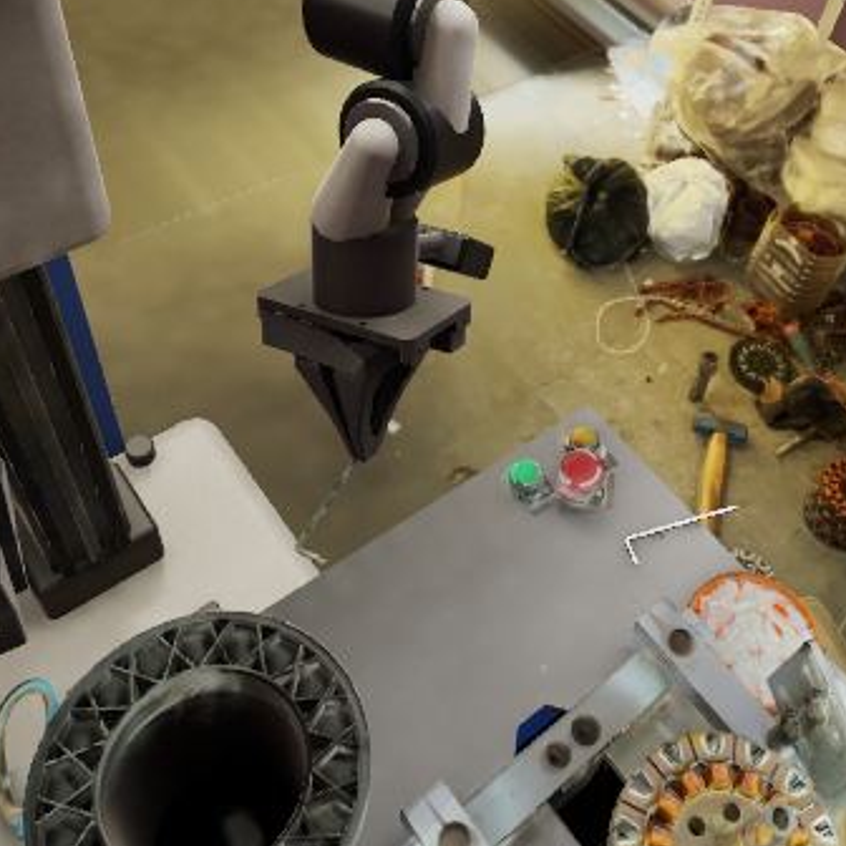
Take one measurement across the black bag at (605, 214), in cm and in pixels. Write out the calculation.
Real size ≈ 22.2 cm
Opposite edges: (605, 159), (605, 266)
Size in the image = 266 - 159 = 107 px
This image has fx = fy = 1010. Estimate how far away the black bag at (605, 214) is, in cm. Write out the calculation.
Depth = focal length × real size / size in the image = 1010 × 22.2 / 107 = 209.6 cm
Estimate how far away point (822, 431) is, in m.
1.909
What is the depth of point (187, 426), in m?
1.498
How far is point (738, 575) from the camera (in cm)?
78.3
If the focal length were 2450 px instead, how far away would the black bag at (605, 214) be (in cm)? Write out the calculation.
Depth = focal length × real size / size in the image = 2450 × 22.2 / 107 = 508.3 cm
